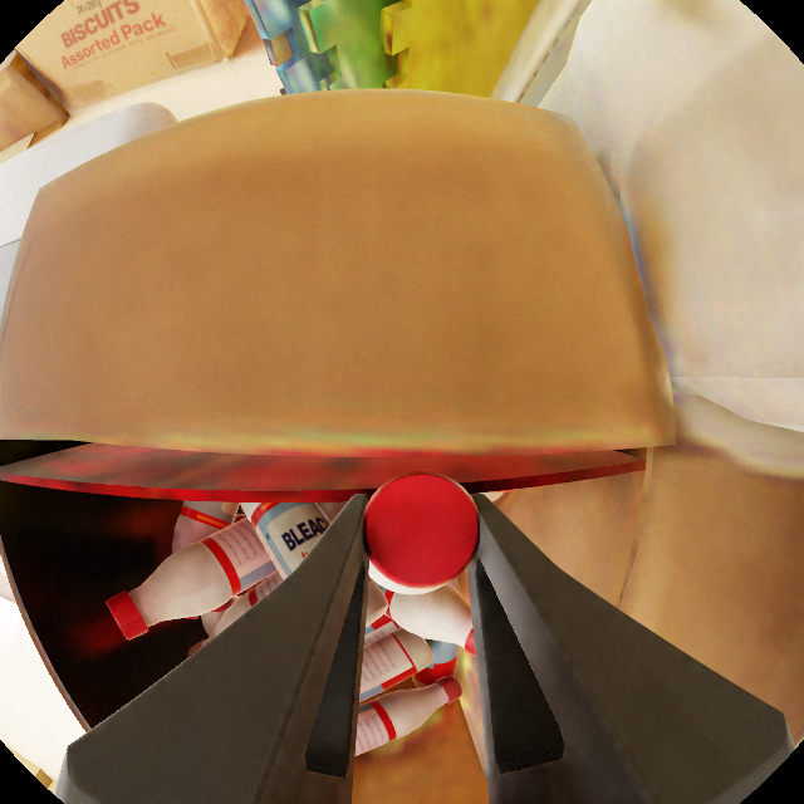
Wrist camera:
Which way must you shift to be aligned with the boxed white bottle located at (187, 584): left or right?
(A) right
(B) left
B

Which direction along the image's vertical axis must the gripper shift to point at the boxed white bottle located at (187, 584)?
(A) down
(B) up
A

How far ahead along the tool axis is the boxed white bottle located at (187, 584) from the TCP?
2.3 cm

